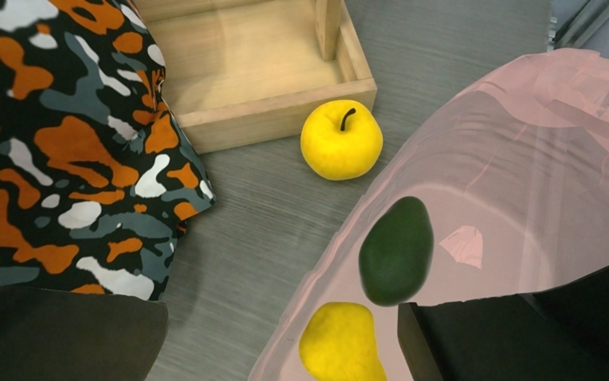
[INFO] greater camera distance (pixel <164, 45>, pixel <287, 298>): Pixel <164, 45>.
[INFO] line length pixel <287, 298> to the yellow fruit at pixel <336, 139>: 154 millimetres.
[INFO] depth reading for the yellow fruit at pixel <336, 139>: 277 millimetres.
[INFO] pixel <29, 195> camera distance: 245 millimetres.
